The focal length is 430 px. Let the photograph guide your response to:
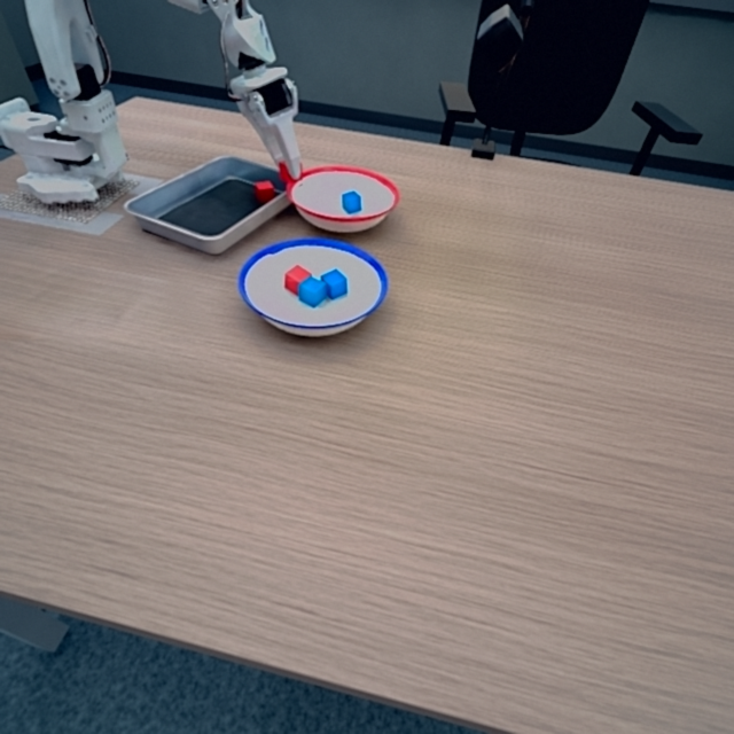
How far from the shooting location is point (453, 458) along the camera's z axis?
0.33 metres

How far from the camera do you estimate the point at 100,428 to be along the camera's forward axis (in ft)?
1.05

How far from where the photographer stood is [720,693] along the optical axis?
0.24 metres

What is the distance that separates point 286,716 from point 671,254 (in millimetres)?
984

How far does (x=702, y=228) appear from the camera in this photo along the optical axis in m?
0.62

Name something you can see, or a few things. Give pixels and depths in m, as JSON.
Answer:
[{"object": "white dish", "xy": [273, 262], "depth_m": 0.442}, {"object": "blue block", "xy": [311, 295], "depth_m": 0.414}, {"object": "grey tray", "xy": [178, 209], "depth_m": 0.541}]

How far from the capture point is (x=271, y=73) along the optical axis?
42.4 cm

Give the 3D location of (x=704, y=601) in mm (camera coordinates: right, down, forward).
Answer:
(211, 146, 269)

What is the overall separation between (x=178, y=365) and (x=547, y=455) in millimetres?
312

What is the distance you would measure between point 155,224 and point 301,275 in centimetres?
19.6

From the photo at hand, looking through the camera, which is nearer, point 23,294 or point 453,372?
point 453,372

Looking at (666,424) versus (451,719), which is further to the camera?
(666,424)

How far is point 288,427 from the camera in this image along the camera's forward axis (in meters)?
0.33

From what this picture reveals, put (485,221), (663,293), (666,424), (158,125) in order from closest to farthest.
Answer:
(666,424), (663,293), (485,221), (158,125)

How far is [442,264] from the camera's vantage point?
50.8 centimetres

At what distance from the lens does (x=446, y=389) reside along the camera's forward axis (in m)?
0.37

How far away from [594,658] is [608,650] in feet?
0.03

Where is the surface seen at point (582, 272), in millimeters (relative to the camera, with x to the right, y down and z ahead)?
(259, -114, 519)
